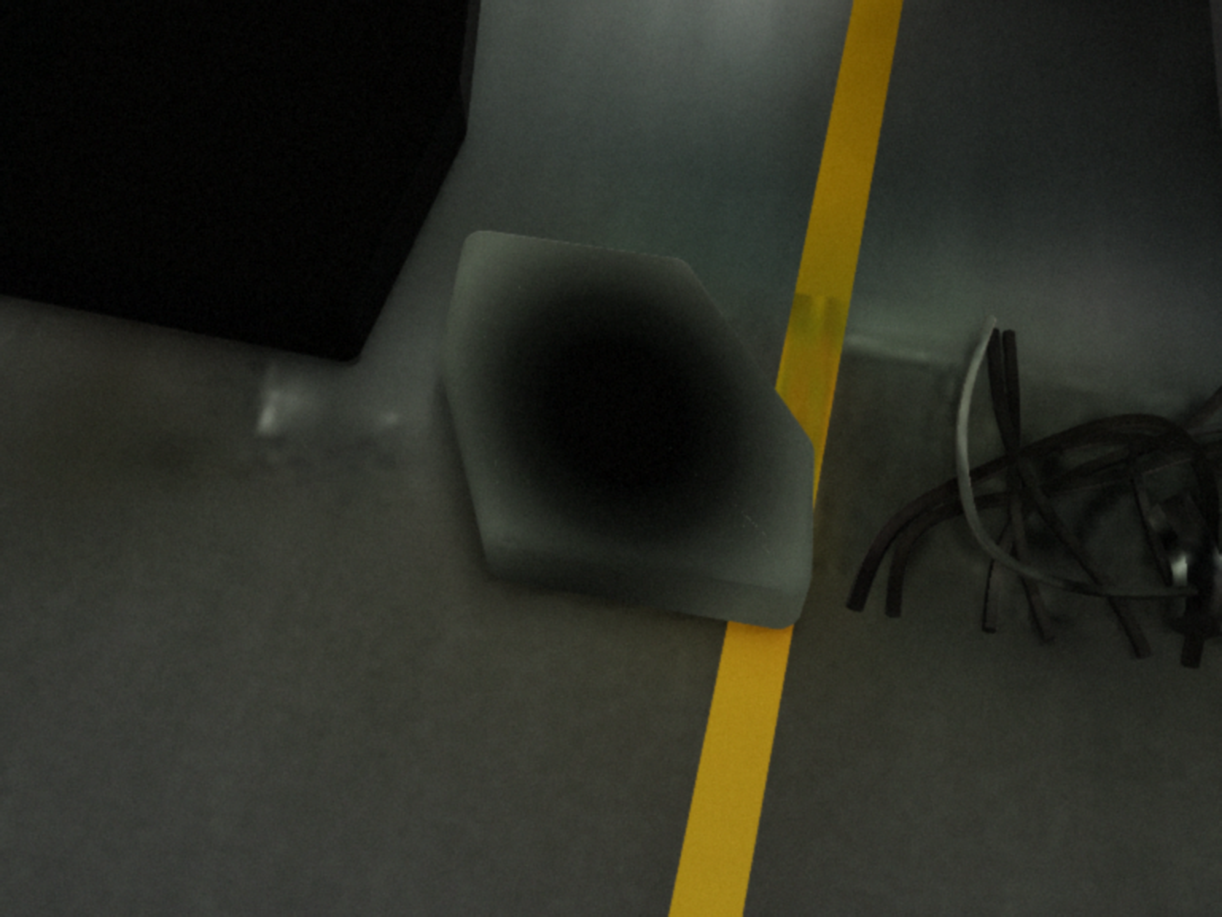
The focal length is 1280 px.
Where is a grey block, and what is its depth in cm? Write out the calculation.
Position in the image: (645, 441)
Endpoints: (447, 394), (814, 459)
Size in the image = √((814 - 447)² + (459 - 394)²) = 373 px
Real size ≈ 22.8 cm
Depth = focal length × real size / size in the image = 1280 × 22.8 / 373 = 78.2 cm
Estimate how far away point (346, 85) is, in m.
0.918
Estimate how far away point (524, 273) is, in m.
0.836
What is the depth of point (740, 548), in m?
0.739
